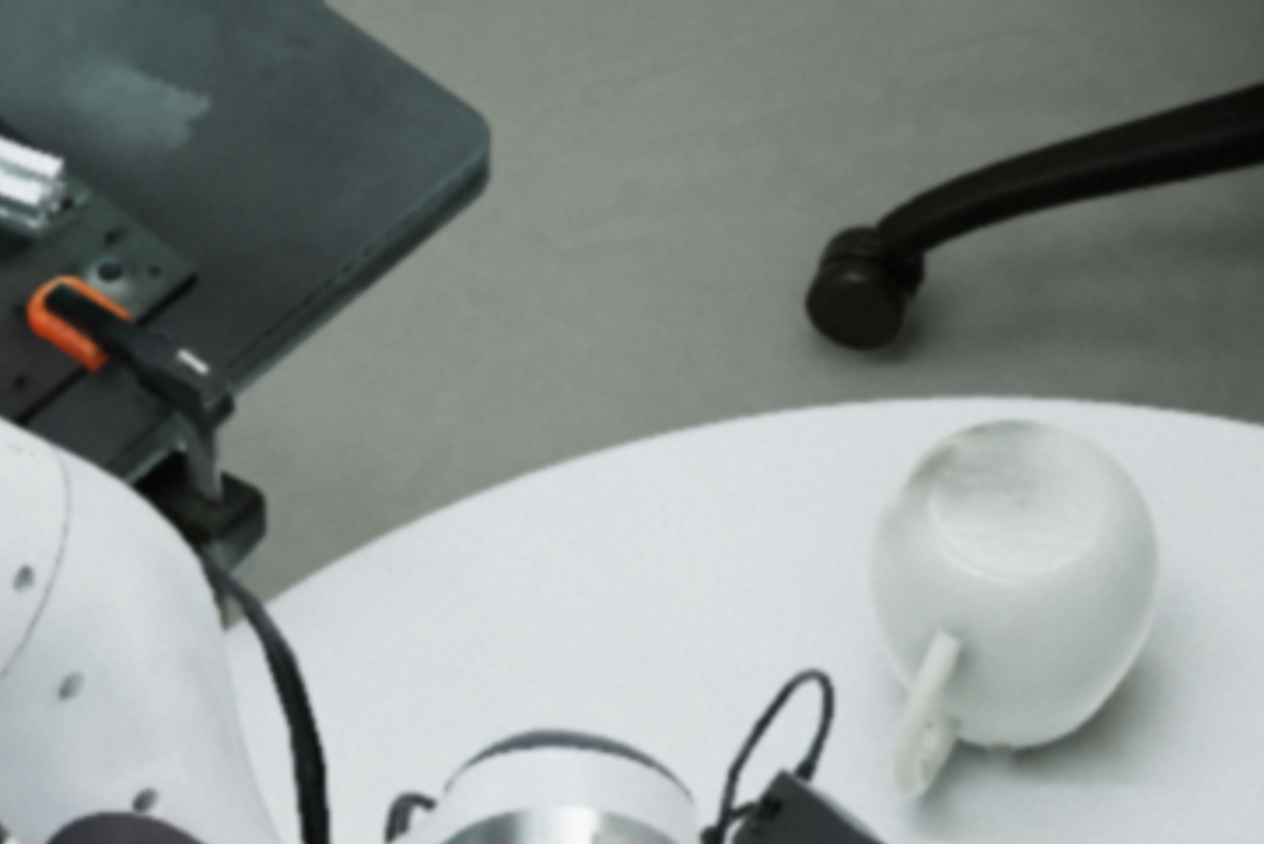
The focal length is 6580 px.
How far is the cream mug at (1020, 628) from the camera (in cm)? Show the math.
Real span ≈ 13.0 cm
Opposite edges: (997, 420), (1034, 745)
Span in pixels = sqrt((1034 - 997)^2 + (745 - 420)^2) = 327 px
Distance = focal length * real span / span in pixels = 6580 * 13.0 / 327 = 261.6 cm
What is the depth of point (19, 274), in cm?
264.3
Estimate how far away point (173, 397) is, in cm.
258.2
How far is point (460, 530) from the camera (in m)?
2.696
